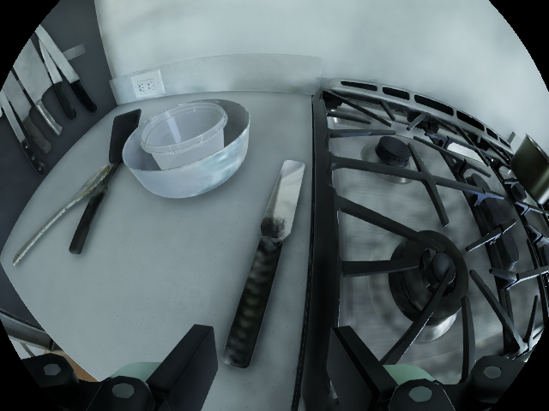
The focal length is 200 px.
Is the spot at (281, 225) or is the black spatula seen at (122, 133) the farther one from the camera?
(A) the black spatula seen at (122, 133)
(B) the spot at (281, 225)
(A)
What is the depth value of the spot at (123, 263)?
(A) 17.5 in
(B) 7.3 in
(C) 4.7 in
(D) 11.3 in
(B)
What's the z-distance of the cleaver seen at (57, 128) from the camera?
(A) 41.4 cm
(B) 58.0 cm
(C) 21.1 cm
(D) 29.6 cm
(D)
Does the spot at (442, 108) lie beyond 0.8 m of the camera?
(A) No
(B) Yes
(A)
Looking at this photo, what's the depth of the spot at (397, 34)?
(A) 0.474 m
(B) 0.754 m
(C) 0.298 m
(C)
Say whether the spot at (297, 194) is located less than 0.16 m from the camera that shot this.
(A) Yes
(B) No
(B)
